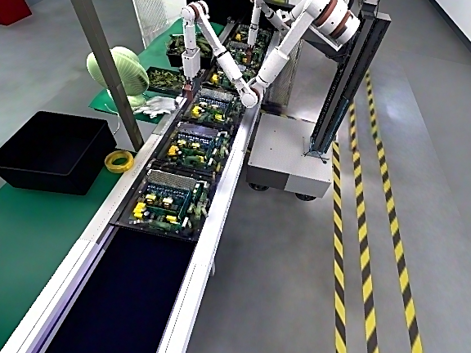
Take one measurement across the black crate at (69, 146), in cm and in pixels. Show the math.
Actual size ~ 30.7 cm
Opposite edges: (45, 191), (56, 112)
Apparent size = sqrt((56 - 45)**2 + (191 - 112)**2) = 80 px
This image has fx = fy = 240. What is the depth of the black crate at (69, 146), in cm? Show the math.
Distance = focal length * actual size / apparent size = 240 * 30.7 / 80 = 92.1 cm
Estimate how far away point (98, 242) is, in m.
0.795
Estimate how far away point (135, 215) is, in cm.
84.7
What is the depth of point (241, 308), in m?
1.406
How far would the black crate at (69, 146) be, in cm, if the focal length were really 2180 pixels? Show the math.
Distance = focal length * actual size / apparent size = 2180 * 30.7 / 80 = 836.6 cm
